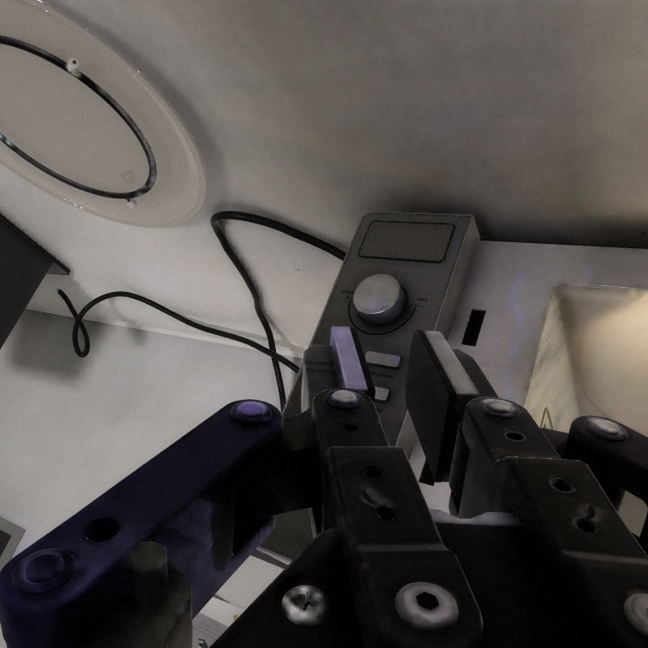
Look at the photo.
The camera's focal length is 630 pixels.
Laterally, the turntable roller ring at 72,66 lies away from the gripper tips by 16.6cm to the left.
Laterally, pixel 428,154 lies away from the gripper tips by 6.7cm to the right.
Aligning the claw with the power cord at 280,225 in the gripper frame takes 2.3cm to the left and 5.5cm down.
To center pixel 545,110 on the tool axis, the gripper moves 11.3cm to the right and 4.9cm up.
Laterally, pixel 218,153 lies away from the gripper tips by 7.1cm to the left.
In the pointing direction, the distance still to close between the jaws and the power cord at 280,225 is 36.9cm.
